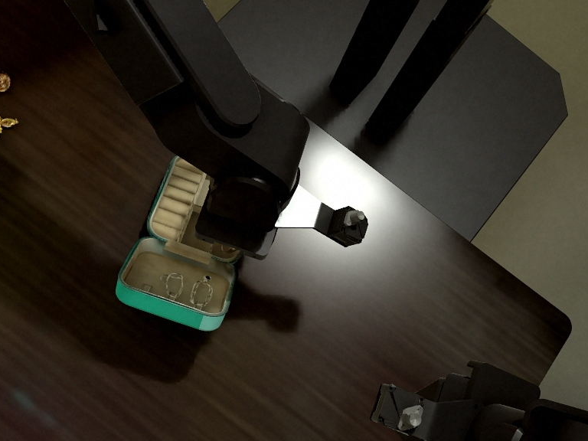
| point <155, 281> compared to point <430, 102>, nearer | point <155, 281> |
| camera depth of the gold earring at <2, 84> | 0.80 m |
| distance from camera to point <467, 131> | 1.44 m |
| point <185, 268> z-depth | 0.75 m |
